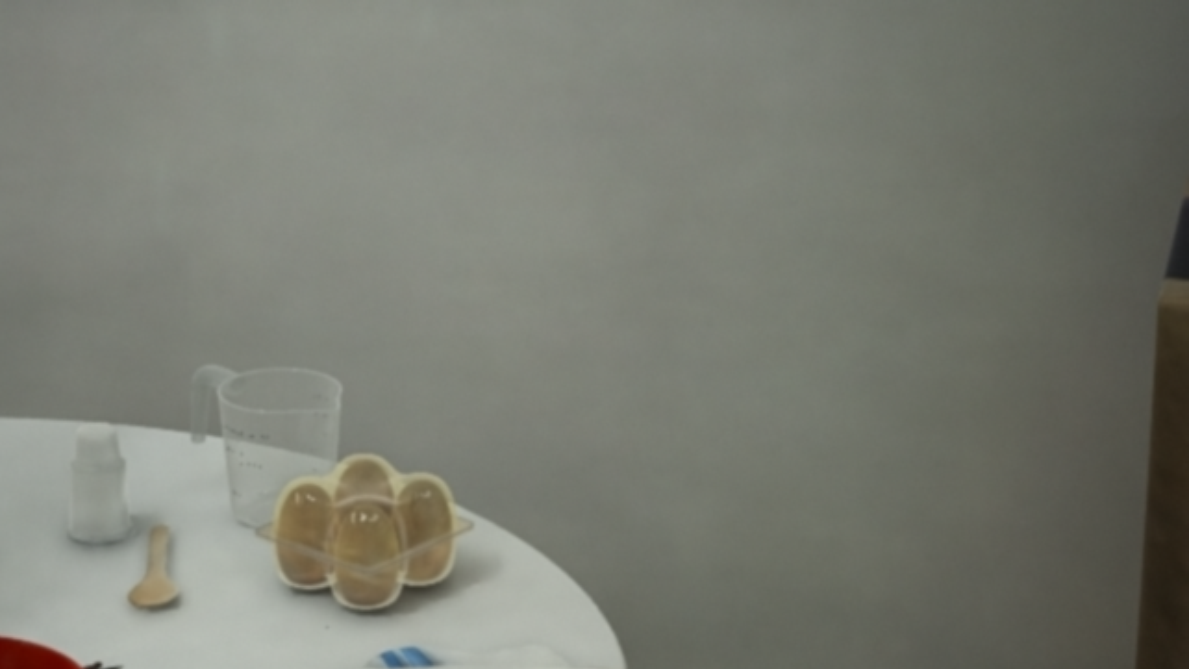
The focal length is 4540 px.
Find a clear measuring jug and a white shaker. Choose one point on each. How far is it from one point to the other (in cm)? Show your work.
Clear measuring jug: at (269, 421), depth ≈ 289.8 cm
White shaker: at (87, 521), depth ≈ 291.5 cm
Difference across the image ≈ 13.3 cm
Depth difference = 291.5 − 289.8 = 1.7 cm
Total distance = √(difference across the image² + depth difference²) = √(13.3² + 1.7²) = 13.4 cm
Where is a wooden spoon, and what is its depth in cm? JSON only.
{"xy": [149, 597], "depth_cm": 283.4}
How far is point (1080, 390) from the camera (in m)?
3.092
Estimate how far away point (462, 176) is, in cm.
316.2
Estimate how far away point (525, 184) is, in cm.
315.0
